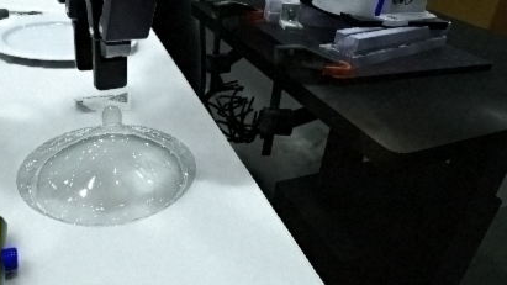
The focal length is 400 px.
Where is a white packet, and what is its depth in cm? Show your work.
Pixel: (119, 100)
Opposite edges: (85, 105), (130, 100)
Size in pixels = sqrt((130 - 85)^2 + (105 - 100)^2) = 45 px
Physical size: about 4.3 cm
Distance from the camera = focal length * physical size / size in pixels = 400 * 4.3 / 45 = 38.2 cm
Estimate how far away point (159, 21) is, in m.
1.156
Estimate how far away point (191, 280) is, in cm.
23.5
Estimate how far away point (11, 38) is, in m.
0.516
